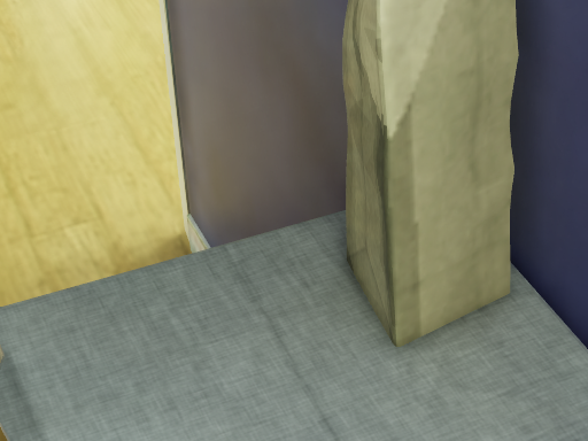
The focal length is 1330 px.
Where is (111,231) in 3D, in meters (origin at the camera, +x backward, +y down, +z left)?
(-2.541, 0.021, 0.348)

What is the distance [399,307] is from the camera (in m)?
1.121

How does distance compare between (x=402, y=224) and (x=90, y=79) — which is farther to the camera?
(x=90, y=79)

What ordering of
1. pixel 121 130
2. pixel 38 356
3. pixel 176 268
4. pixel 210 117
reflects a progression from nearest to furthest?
1. pixel 38 356
2. pixel 176 268
3. pixel 210 117
4. pixel 121 130

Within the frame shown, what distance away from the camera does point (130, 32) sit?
122.71 inches

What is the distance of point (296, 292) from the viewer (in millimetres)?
1204

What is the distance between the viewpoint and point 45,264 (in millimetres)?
2472

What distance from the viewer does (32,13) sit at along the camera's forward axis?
3.207 metres

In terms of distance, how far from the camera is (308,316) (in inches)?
46.41

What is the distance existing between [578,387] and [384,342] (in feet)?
0.551

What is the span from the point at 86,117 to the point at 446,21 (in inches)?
75.82

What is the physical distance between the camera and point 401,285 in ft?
3.641

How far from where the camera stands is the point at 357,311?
46.49 inches

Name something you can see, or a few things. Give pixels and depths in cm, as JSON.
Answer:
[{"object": "paper bag", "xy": [439, 61], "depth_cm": 101.7}]

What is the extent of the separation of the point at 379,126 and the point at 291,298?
0.739 ft

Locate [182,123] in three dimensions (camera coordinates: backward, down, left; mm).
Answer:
(-2302, -168, 194)

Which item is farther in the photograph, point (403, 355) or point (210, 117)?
point (210, 117)

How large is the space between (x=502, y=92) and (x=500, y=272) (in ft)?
0.579
